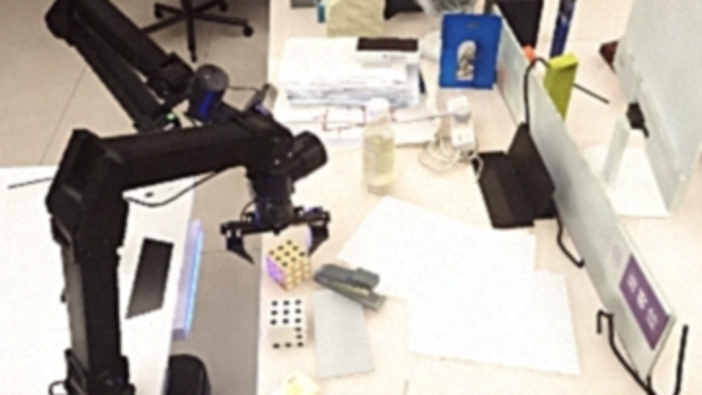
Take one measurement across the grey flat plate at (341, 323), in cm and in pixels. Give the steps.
Real span ≈ 8.3 cm
Edges: (315, 335), (365, 328)
Span in pixels = √((365 - 315)² + (335 - 328)²) = 50 px
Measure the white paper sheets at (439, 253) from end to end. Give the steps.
Real span ≈ 29.5 cm
Edges: (362, 223), (506, 280)
Span in pixels = √((506 - 362)² + (280 - 223)²) = 155 px
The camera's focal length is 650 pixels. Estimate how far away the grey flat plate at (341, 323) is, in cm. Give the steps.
Depth = focal length · real span / span in pixels = 650 · 8.3 / 50 = 107.9 cm
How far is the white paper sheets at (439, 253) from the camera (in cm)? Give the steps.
Depth = focal length · real span / span in pixels = 650 · 29.5 / 155 = 123.7 cm
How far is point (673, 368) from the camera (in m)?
1.007
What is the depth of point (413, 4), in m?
1.951
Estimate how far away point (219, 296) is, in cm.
210.9
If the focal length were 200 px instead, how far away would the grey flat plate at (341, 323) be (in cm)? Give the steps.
Depth = focal length · real span / span in pixels = 200 · 8.3 / 50 = 33.2 cm
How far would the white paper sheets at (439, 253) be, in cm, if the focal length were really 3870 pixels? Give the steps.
Depth = focal length · real span / span in pixels = 3870 · 29.5 / 155 = 736.5 cm
